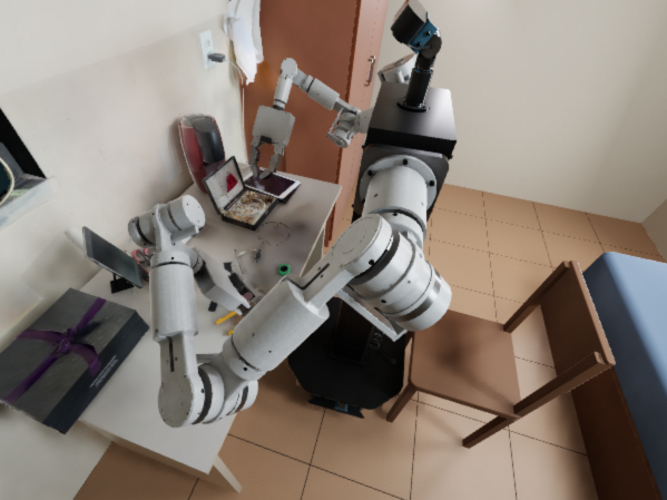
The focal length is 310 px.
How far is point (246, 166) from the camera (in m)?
1.553
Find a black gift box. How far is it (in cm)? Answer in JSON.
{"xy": [116, 354], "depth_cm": 83.8}
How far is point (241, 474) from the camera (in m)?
1.322
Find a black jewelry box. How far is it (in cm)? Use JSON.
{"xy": [214, 175], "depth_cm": 121.9}
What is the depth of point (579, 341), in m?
0.904
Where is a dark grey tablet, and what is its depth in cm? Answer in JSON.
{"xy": [125, 263], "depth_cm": 99.9}
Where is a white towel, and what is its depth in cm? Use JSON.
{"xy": [247, 59], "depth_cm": 147.7}
